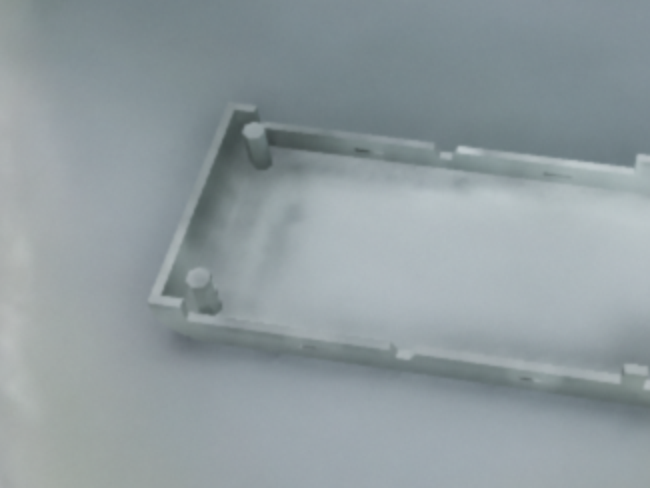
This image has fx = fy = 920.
Using depth, how far is the spot at pixel (583,319) from the spot at pixel (253,301)? (in inches)
around 2.1 inches
Can you tell how far the spot at pixel (557,233) is from the camera? (in inches)
around 5.9 inches
Kindly provide the distance between the spot at pixel (643,359) and the spot at pixel (351,343). (in inches)
around 1.7 inches
How far back from the lens is the spot at pixel (643,359)? (in inches)
around 5.3 inches
Need depth of the spot at pixel (583,319) from the camera. (in inches)
around 5.5 inches
If you measured straight from the spot at pixel (557,233) to the spot at pixel (457,157) with a ruler, what would you get? (in inches)
around 0.9 inches
Determine whether the spot at pixel (365,323) is positioned at a distance of less than 9 inches from the camera. Return a boolean.
true
What's the range from the camera to the spot at pixel (351,343)? (in inches)
around 5.4 inches
